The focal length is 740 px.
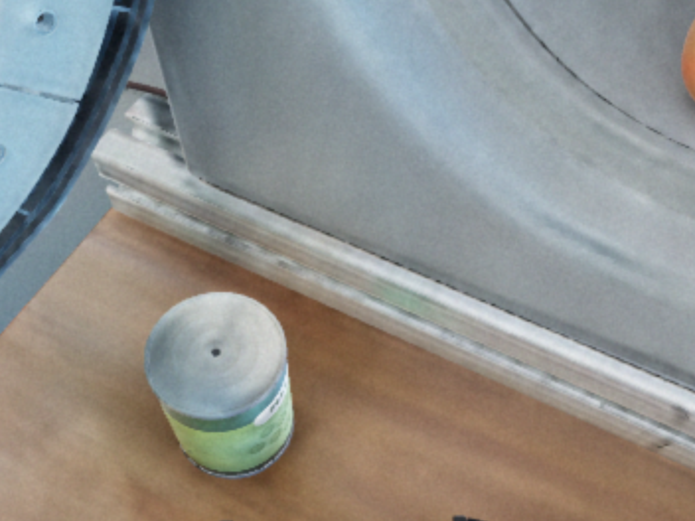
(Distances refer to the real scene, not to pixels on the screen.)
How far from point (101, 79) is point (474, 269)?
0.423 feet

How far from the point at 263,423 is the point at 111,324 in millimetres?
98

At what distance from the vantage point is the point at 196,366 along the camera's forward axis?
22.6cm

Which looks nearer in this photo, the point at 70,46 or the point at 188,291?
the point at 70,46

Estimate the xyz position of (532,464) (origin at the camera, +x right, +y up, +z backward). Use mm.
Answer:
(68, -76, -266)

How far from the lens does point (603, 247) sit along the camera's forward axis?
0.22m

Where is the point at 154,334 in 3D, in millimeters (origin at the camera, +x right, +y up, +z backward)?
(-59, -24, -232)

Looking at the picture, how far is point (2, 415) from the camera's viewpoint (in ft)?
0.91

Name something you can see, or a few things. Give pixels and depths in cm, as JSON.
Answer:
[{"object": "green can", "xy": [239, 427], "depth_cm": 22.7}]

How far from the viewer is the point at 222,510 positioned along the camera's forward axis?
0.26 metres

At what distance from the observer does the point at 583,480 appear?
263mm

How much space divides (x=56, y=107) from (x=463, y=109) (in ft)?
0.36

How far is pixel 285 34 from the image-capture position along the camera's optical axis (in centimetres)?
21.1

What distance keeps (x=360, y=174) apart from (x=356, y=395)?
0.294 feet

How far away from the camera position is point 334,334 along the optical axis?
29.8 centimetres

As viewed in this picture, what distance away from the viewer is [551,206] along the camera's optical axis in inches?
8.67

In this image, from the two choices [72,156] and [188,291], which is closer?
[72,156]
